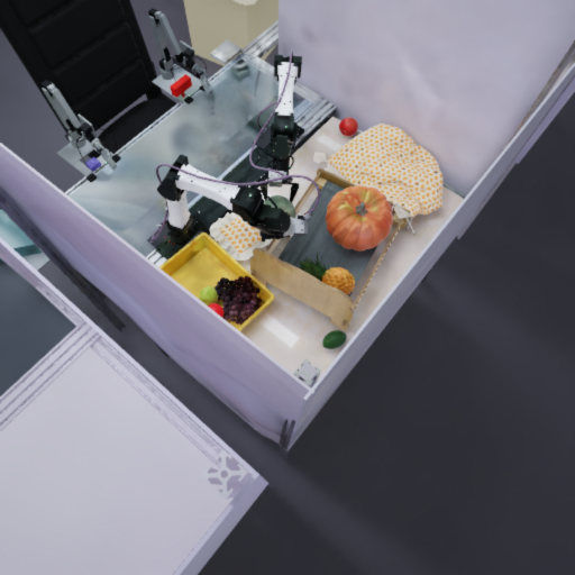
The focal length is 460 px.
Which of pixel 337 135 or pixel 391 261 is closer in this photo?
pixel 391 261

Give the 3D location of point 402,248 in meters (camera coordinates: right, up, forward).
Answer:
(0.440, 0.148, 1.757)

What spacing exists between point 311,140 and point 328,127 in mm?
106

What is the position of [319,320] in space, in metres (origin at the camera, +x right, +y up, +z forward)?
(0.114, -0.117, 1.632)

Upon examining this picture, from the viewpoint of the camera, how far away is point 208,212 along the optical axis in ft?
5.897

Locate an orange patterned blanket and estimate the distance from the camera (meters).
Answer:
(366, 152), 1.839 meters

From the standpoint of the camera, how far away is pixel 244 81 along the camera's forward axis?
2.082 metres

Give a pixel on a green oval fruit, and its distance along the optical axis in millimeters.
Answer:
(332, 343), 1539 millimeters

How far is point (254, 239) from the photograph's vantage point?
5.617 feet

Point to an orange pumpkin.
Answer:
(353, 213)

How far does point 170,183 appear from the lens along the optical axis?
130.7 cm

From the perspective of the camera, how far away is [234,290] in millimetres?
1602

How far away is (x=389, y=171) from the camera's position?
70.90 inches

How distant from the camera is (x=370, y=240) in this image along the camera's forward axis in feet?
5.152

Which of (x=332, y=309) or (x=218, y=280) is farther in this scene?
(x=218, y=280)

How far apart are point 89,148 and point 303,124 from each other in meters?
0.907

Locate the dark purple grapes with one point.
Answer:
(245,303)

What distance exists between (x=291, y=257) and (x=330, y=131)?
2.218ft

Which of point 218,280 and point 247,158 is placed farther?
point 247,158

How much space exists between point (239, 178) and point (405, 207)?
66.9 centimetres

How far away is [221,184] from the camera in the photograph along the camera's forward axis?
1302mm
